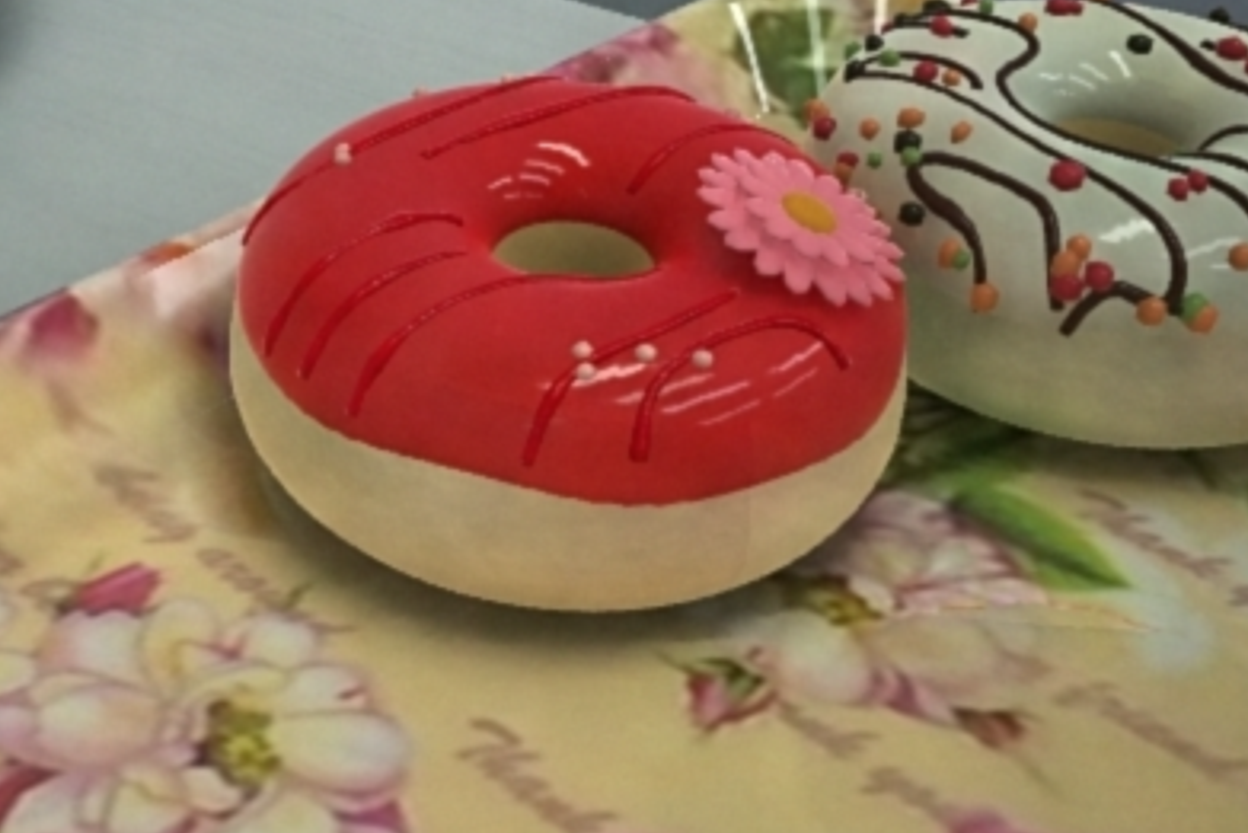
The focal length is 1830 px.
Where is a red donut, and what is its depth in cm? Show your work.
Location: (512, 295)
Opposite edges: (233, 307), (905, 380)
Apparent size = √((905 - 233)² + (380 - 307)²) = 676 px
Actual size ≈ 6.2 cm
Depth = focal length · actual size / apparent size = 1830 · 6.2 / 676 = 16.8 cm
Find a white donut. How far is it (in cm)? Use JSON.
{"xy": [1230, 234], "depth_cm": 17.7}
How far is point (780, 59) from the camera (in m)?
0.255
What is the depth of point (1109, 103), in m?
0.209
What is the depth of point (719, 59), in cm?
25.0
